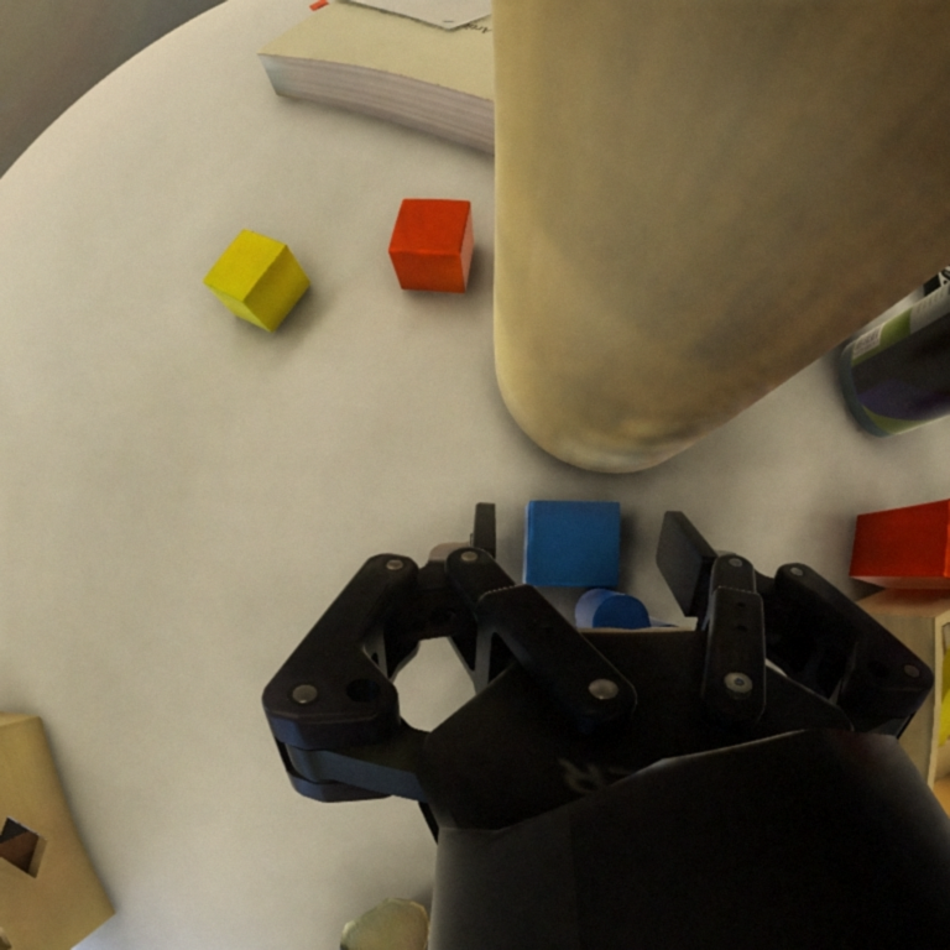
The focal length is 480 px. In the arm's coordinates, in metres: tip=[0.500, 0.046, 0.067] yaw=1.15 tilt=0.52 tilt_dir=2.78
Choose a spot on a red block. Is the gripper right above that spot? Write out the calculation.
Red block: at (427, 251)
Spot straight below the gripper: (574, 526)
Gap right in the image ≈ -0.061 m
Gap up in the image ≈ 0.099 m
Image right, in the arm's axes = (cos(yaw), sin(yaw)) = (cos(1.15), sin(1.15)) = (0.408, 0.913)
Image up, in the arm's axes = (-sin(yaw), cos(yaw)) = (-0.913, 0.408)
Move = gap right × image right + gap up × image up = -0.061 × (0.408, 0.913) + 0.099 × (-0.913, 0.408) = (-0.115, -0.015) m
Target = tip + move = (0.500, 0.046) + (-0.115, -0.015) = (0.385, 0.031) m
Distance to move = √((-0.115)² + (-0.015)²) = 0.116 m
Lined up (within 0.02 m)? 0.116 ≥ 0.02, so no
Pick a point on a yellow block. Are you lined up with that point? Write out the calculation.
Yellow block: at (254, 283)
Spot straight below the gripper: (574, 526)
Gap right in the image ≈ -0.132 m
Gap up in the image ≈ 0.087 m
Image right, in the arm's axes = (cos(yaw), sin(yaw)) = (cos(1.15), sin(1.15)) = (0.408, 0.913)
Image up, in the arm's axes = (-sin(yaw), cos(yaw)) = (-0.913, 0.408)
Move = gap right × image right + gap up × image up = -0.132 × (0.408, 0.913) + 0.087 × (-0.913, 0.408) = (-0.133, -0.085) m
Target = tip + move = (0.500, 0.046) + (-0.133, -0.085) = (0.367, -0.039) m
Distance to move = √((-0.133)² + (-0.085)²) = 0.158 m
Lined up (within 0.02 m)? 0.158 ≥ 0.02, so no
